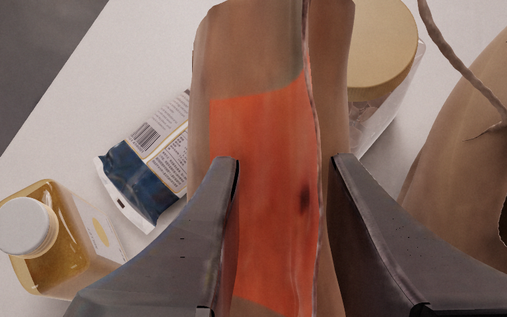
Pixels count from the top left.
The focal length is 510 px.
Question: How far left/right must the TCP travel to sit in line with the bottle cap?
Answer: Left by 0.164 meters

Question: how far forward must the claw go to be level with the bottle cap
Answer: 0.159 meters

